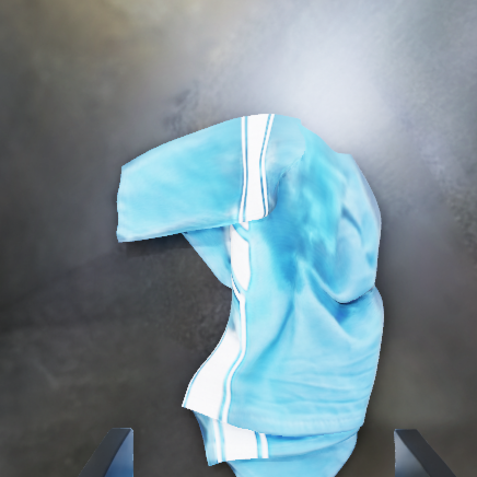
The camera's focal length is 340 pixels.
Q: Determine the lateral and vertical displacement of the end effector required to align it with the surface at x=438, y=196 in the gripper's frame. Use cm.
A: 14.9 centimetres to the right, 10.3 centimetres up
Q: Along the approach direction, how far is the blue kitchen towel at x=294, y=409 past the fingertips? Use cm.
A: 12.6 centimetres
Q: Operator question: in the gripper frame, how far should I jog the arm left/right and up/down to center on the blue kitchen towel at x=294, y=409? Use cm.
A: 2.7 centimetres to the right, 5.7 centimetres down
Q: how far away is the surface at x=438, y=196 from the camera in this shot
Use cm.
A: 28.1 centimetres
